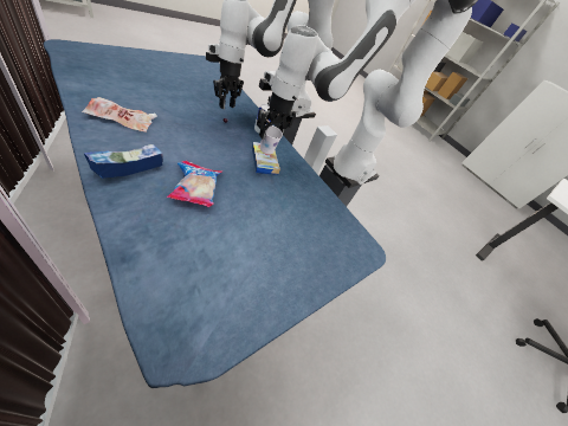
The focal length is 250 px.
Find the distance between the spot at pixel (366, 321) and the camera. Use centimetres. 147
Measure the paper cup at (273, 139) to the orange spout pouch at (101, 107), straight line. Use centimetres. 58
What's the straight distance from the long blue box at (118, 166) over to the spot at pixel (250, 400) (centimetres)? 104
